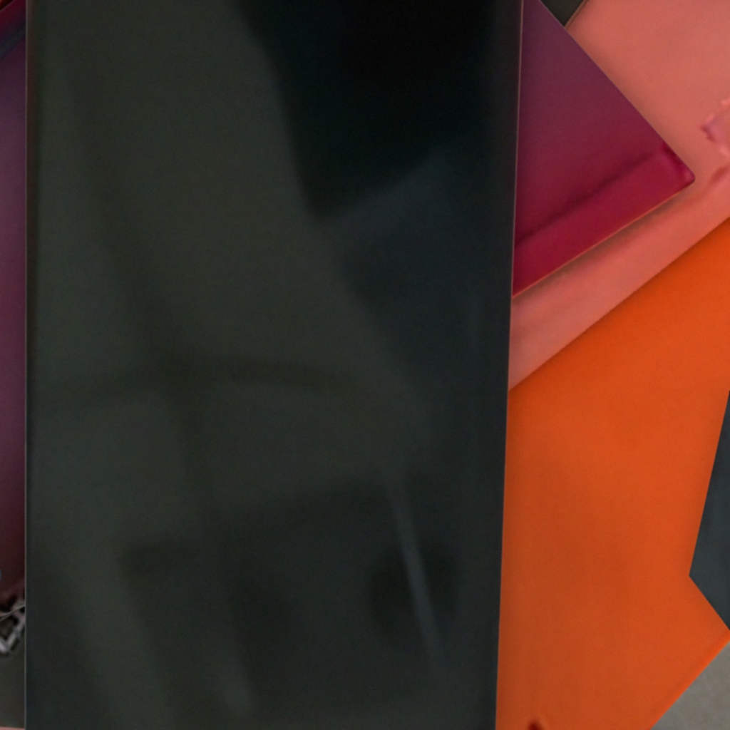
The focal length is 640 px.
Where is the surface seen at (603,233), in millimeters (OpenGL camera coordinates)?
(37, 20, -99)

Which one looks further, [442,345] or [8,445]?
[8,445]

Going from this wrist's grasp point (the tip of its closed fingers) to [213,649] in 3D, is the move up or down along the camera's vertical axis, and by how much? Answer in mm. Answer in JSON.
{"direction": "down", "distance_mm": 32}

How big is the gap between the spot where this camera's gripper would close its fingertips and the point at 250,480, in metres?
0.031

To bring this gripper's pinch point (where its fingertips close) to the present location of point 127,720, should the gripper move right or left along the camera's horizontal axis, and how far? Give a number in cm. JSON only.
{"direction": "left", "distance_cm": 3.5}

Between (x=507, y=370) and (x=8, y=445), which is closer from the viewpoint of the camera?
(x=507, y=370)

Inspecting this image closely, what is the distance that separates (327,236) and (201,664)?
0.069 meters

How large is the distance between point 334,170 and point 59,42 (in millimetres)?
52

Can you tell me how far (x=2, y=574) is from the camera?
0.115 meters

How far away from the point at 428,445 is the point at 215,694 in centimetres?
5.0

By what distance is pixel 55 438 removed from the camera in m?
0.104

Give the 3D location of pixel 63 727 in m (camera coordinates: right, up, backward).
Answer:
(-0.048, -0.058, -0.102)

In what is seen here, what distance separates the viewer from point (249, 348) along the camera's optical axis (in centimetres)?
9.9

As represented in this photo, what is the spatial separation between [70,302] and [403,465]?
60 millimetres

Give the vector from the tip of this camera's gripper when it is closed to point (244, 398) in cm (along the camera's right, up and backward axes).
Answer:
(-1.6, 0.7, -2.7)

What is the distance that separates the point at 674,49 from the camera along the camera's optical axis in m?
0.106

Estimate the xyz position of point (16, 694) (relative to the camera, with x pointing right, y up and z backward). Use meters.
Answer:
(-0.064, -0.061, -0.119)

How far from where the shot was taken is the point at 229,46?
10.1 cm

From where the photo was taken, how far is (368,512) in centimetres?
9.5

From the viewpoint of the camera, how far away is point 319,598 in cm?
9.6

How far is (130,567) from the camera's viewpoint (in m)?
0.101

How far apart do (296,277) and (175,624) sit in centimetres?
5.7

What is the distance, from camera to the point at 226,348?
0.328ft

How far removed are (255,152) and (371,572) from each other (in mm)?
66
